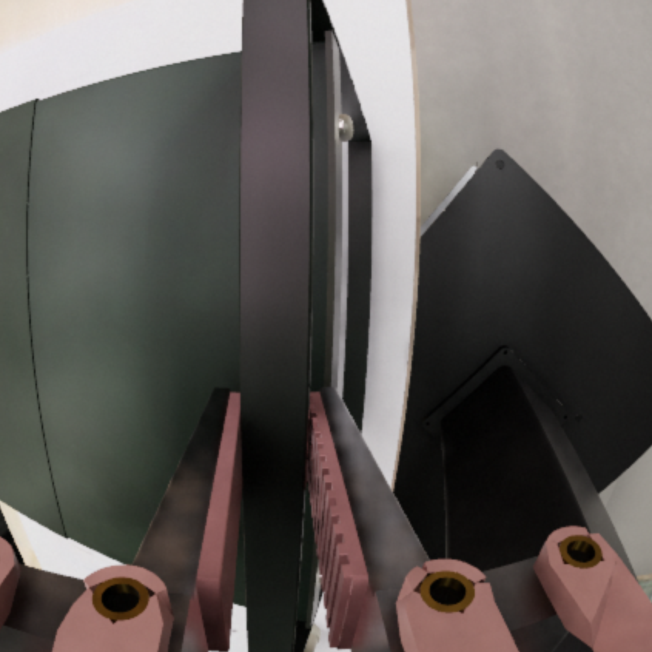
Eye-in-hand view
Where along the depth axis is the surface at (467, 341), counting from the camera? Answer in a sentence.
The camera is separated from the surface at (467, 341) by 58.7 cm.
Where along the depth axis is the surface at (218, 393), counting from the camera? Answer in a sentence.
The camera is separated from the surface at (218, 393) by 9.2 cm.
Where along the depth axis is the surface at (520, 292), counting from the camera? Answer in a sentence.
The camera is separated from the surface at (520, 292) by 55.2 cm.
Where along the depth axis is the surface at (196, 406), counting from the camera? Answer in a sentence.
The camera is separated from the surface at (196, 406) by 13.0 cm.
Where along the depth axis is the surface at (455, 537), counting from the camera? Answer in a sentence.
The camera is separated from the surface at (455, 537) by 36.7 cm.
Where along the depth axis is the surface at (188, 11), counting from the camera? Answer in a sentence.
The camera is separated from the surface at (188, 11) by 23.2 cm.
